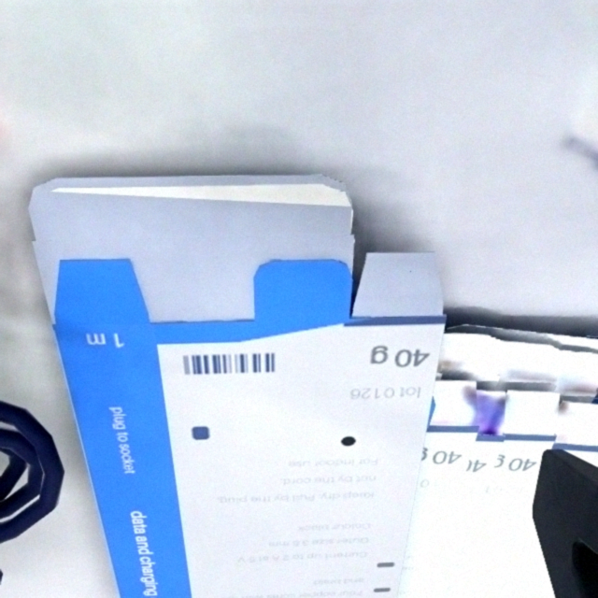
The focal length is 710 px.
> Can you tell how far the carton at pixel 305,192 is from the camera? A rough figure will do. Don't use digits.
thirteen centimetres
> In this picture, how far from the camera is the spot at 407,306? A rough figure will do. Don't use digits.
fifteen centimetres
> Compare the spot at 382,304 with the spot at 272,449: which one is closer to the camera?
the spot at 382,304
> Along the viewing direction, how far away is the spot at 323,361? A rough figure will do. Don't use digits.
sixteen centimetres
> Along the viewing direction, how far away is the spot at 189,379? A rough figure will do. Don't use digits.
sixteen centimetres
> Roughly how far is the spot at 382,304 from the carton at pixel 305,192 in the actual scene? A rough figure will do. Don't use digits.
three centimetres
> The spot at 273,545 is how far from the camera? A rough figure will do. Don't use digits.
twenty centimetres
